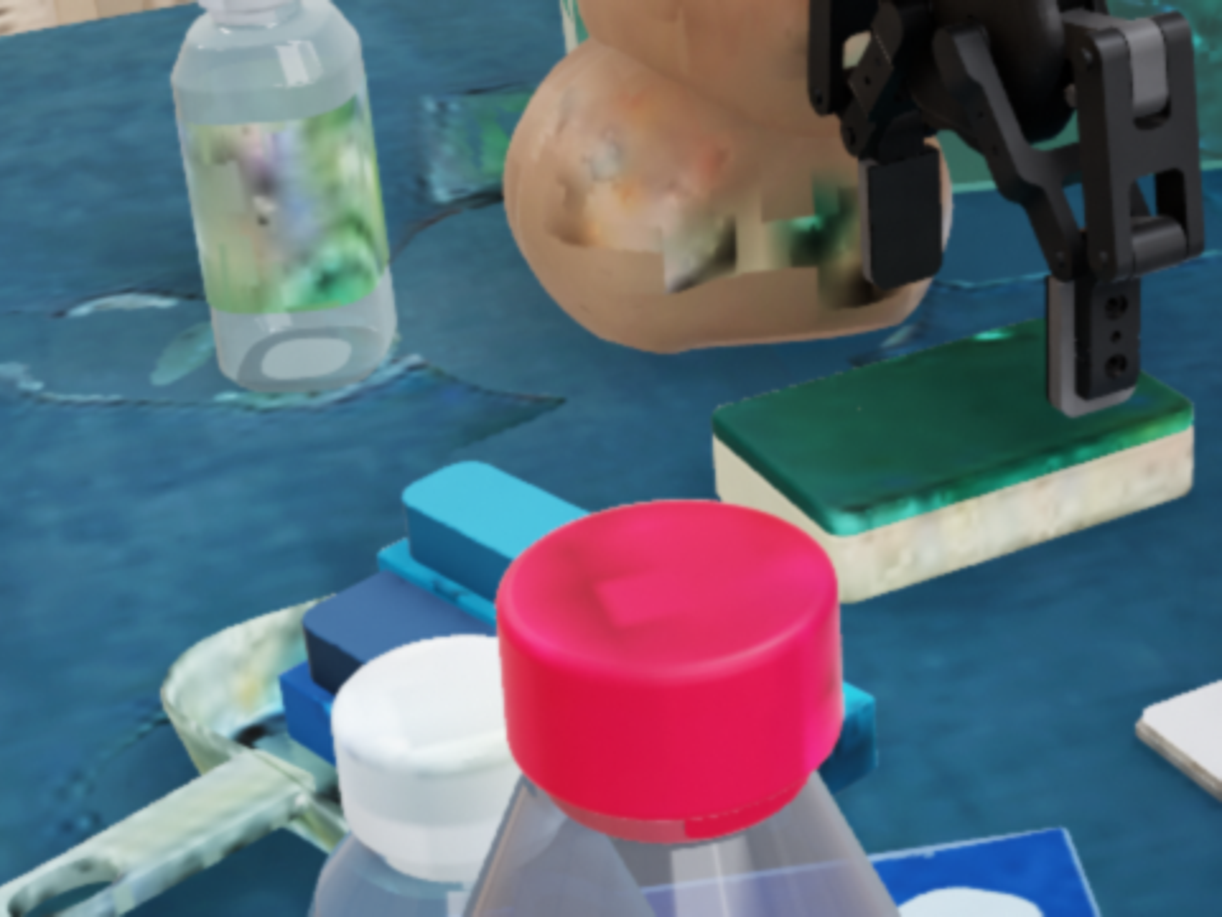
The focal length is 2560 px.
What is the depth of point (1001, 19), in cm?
61.3
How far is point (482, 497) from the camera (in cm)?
62.2
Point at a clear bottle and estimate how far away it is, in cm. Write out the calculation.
Location: (266, 82)
Edge pixels: (260, 23), (310, 389)
Apparent size = sqrt((310 - 260)^2 + (389 - 23)^2) = 369 px
True size ≈ 11.7 cm
Depth = focal length * true size / apparent size = 2560 * 11.7 / 369 = 81.2 cm
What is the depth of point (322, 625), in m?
0.616
